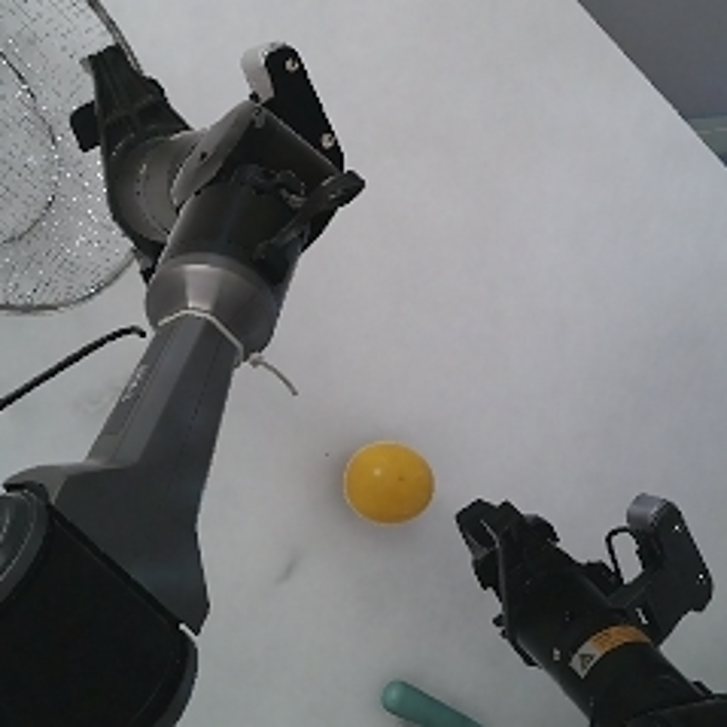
Hey, how wide's the yellow lemon at (403, 488)? I need it in cm.
about 6.1 centimeters
What's the depth to the teal green peeler at (396, 698)? I need it in cm.
about 121.6 centimeters
